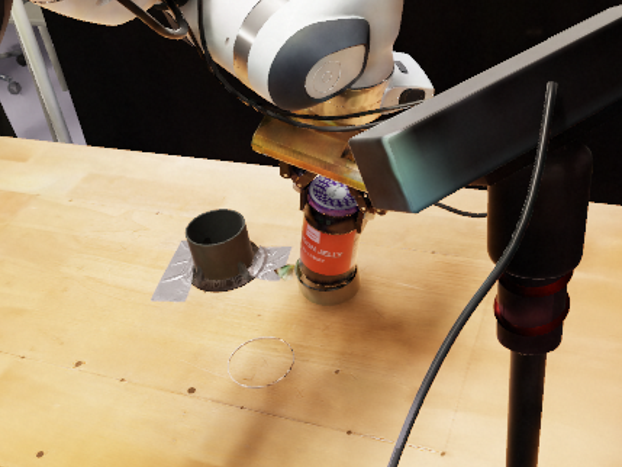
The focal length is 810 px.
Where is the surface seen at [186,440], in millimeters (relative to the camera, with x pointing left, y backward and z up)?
(134, -873, -222)

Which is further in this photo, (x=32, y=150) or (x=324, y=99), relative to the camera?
(x=32, y=150)

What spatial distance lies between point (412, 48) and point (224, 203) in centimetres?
43.3

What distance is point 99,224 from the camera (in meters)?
1.220

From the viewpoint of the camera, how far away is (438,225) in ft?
3.603

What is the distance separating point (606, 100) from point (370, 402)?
550 mm

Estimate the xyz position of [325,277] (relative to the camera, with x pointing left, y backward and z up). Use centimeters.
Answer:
(-1.8, -98.4, -5.4)

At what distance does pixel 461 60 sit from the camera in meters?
1.331

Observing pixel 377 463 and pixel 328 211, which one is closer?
pixel 377 463

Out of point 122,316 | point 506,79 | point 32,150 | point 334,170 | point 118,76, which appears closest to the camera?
point 506,79

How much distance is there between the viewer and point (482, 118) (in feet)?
1.193

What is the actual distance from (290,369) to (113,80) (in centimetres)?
93.3

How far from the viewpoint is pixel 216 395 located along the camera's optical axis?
0.917 meters

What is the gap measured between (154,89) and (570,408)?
1.106 metres

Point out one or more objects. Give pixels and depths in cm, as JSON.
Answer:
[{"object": "black cylindrical holder", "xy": [226, 267], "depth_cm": 105.0}, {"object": "dark jar", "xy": [335, 244], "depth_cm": 94.4}, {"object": "wide ring", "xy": [339, 295], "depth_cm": 99.6}]

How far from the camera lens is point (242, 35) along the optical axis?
0.688 metres

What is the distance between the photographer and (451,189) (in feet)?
1.184

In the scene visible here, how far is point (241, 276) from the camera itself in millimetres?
1063
